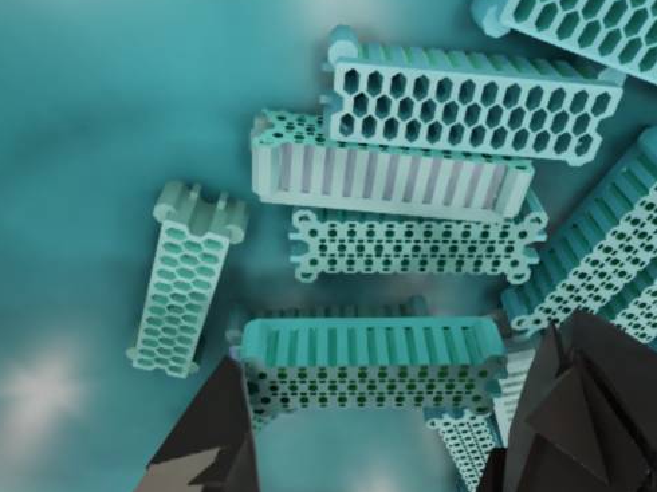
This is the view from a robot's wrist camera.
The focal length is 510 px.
If I'm looking through this camera, how far away is the teal insert block at pixel (164, 329)?
(A) 80 millimetres
(B) 122 millimetres
(B) 122 millimetres
What distance separates the point at (405, 384) from the camera?
(A) 221 millimetres
(B) 148 millimetres
(C) 330 millimetres
(D) 99 millimetres
(D) 99 millimetres
Depth estimate for the point at (188, 361), please.
(A) 202 millimetres
(B) 127 millimetres
(B) 127 millimetres
I'd like the distance from the camera to the point at (291, 346).
(A) 378 millimetres
(B) 194 millimetres
(C) 100 millimetres
(C) 100 millimetres
Taking depth into account, what's the distance between the point at (405, 384) and the teal insert block at pixel (164, 329)?
(A) 59 millimetres
(B) 28 millimetres
(A) 59 millimetres
